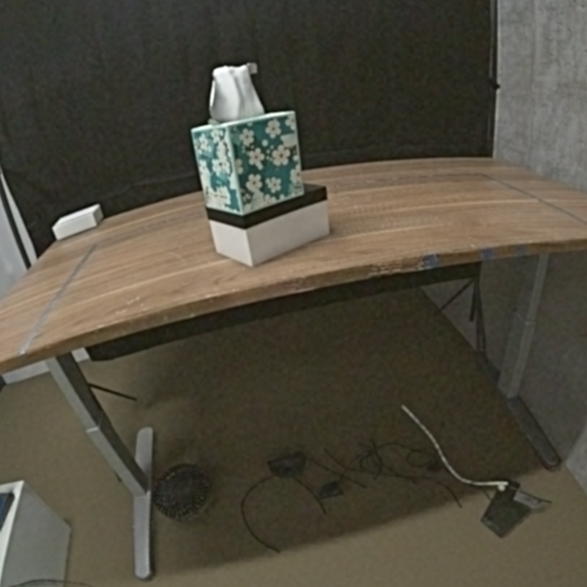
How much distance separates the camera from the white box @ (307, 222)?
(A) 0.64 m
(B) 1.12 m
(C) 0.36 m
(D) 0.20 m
A

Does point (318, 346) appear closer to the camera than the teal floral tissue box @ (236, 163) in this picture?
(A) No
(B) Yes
A

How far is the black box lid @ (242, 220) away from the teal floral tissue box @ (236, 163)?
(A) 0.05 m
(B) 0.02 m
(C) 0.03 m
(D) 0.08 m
D

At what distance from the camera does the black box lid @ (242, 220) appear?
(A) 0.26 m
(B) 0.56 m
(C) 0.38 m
B

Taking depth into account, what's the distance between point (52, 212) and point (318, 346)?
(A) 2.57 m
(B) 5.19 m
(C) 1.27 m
C

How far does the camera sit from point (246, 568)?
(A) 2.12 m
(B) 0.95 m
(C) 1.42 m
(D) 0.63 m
B

